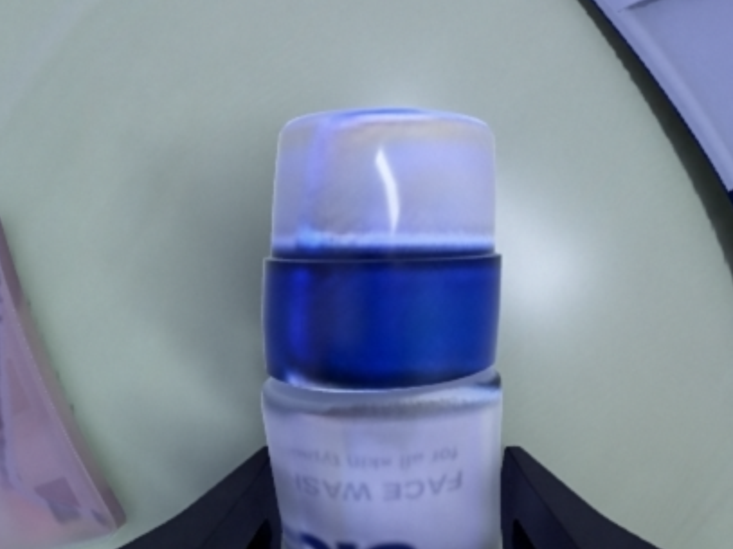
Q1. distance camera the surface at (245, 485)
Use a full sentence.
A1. The image puts the surface at (245, 485) at a depth of 3.0 in.

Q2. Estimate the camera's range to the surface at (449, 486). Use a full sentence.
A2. The depth at the surface at (449, 486) is 3.1 in.

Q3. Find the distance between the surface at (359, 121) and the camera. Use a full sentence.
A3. From where the picture was taken, the surface at (359, 121) is about 2.8 in away.

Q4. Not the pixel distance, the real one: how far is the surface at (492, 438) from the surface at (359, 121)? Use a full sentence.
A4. The surface at (492, 438) and the surface at (359, 121) are 2.3 in apart.

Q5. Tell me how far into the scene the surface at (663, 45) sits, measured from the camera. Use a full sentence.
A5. The depth of the surface at (663, 45) is 4.4 in.

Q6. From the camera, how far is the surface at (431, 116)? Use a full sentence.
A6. In this image, the depth of the surface at (431, 116) is roughly 2.9 in.

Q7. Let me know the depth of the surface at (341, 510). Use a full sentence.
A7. The depth of the surface at (341, 510) is 3.1 in.

